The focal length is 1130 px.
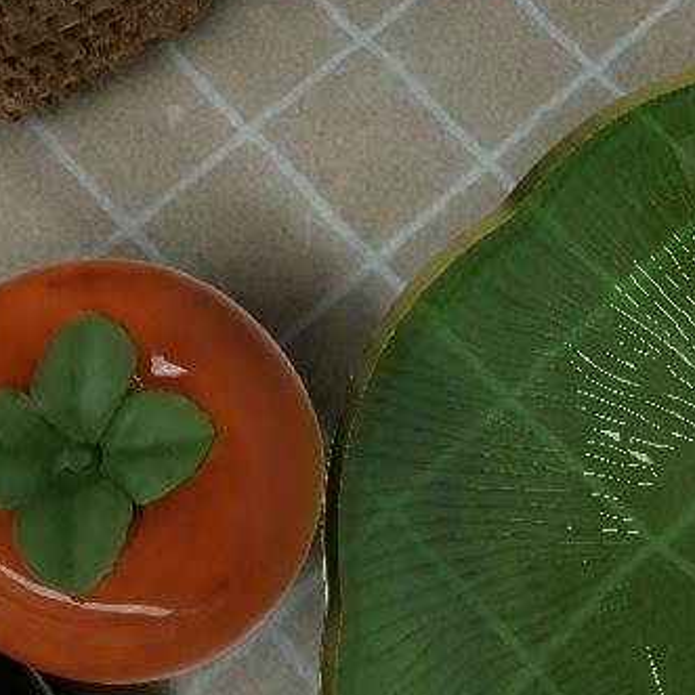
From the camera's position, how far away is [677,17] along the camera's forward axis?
29.7 centimetres

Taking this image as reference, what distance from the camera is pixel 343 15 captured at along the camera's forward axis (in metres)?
0.30

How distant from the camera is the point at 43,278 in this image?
22.5 cm

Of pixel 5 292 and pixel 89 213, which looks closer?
pixel 5 292

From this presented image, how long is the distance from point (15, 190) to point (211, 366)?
100 mm

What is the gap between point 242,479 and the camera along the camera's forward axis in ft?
0.69

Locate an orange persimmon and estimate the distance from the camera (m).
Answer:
(64,393), 0.217 m

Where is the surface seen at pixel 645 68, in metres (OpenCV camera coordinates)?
(0.078, -0.073, 0.293)

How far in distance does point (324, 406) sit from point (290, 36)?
0.328ft

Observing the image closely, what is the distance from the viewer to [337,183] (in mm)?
285

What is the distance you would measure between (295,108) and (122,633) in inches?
5.67

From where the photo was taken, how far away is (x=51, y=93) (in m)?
0.28

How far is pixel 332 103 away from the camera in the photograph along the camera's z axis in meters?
0.29

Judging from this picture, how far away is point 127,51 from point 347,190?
6.5 centimetres

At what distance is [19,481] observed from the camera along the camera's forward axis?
0.21m

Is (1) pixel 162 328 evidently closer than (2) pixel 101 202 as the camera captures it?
Yes

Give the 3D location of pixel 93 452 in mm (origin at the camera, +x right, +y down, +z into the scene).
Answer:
(-48, 20, 219)
